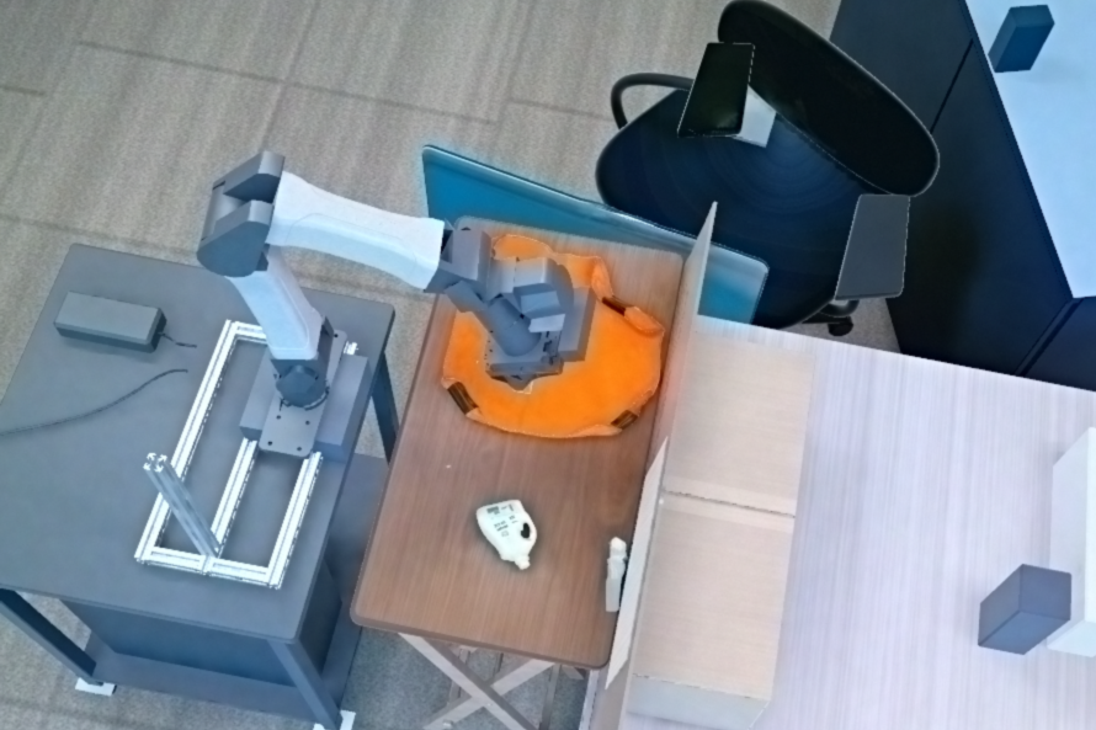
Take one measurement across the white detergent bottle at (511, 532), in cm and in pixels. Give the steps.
True size ≈ 8.7 cm
Edges: (493, 504), (529, 559)
Size in the image = √((529 − 493)² + (559 − 504)²) = 66 px
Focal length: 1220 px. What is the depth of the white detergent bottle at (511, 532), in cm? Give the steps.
Distance from the camera = focal length × true size / size in the image = 1220 × 8.7 / 66 = 160.8 cm
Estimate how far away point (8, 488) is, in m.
1.656
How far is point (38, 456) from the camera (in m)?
1.679
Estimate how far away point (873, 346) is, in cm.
267.7
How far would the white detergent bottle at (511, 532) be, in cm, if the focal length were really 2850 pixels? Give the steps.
Distance from the camera = focal length × true size / size in the image = 2850 × 8.7 / 66 = 375.7 cm
